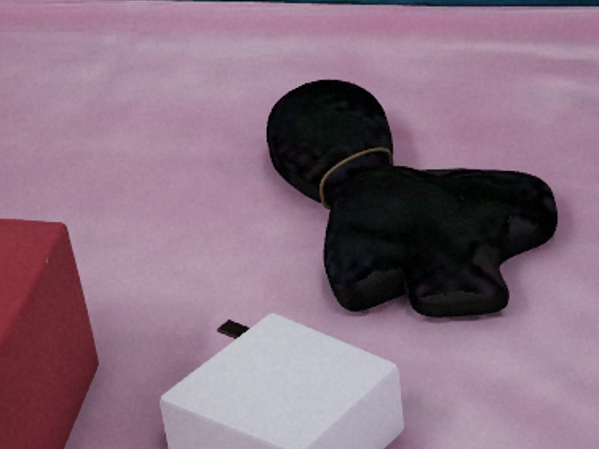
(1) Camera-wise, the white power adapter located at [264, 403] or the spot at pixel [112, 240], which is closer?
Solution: The white power adapter located at [264, 403]
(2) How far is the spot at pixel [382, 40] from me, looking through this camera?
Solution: 74.4 centimetres
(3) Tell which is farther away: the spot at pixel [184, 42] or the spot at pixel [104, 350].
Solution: The spot at pixel [184, 42]
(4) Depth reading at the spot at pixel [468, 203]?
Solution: 61.0 centimetres
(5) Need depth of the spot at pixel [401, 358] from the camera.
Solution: 56.0 centimetres
